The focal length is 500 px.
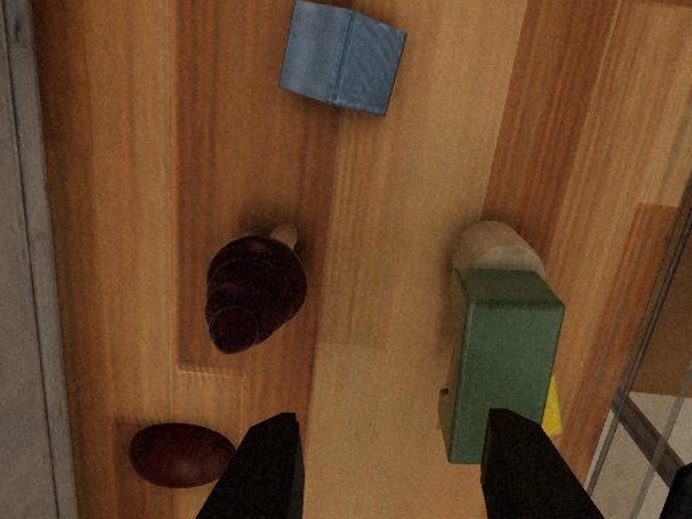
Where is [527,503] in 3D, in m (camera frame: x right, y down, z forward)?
(0.034, 0.045, 0.091)

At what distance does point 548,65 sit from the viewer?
0.178 metres

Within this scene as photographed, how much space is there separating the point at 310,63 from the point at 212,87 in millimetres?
39

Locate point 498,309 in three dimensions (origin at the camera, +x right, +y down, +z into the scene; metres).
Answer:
(0.045, 0.015, 0.147)

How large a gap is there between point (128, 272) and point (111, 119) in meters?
0.060

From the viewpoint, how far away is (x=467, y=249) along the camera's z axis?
0.183m

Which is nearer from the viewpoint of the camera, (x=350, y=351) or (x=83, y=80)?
(x=83, y=80)

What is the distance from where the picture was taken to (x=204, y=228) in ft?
0.667

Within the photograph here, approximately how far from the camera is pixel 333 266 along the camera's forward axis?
0.679ft

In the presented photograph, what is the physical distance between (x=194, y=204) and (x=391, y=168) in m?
0.078

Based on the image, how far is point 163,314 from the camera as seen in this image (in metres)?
0.217

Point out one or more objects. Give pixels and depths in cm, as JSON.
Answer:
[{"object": "blue block", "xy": [332, 36], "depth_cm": 16.3}, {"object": "dark red tiered cone", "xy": [236, 313], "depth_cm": 14.0}, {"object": "natural wood cylinder", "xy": [478, 238], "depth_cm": 18.3}, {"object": "green arch block", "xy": [497, 325], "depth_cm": 14.8}, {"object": "dark red egg", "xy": [149, 459], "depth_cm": 22.6}]

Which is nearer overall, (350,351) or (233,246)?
(233,246)

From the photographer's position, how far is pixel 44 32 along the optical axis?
18.2 cm

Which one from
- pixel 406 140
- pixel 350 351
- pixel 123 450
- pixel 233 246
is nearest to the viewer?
pixel 233 246

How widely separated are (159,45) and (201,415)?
155 mm

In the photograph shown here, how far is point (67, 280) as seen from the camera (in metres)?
0.213

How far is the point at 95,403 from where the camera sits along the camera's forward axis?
0.233 m
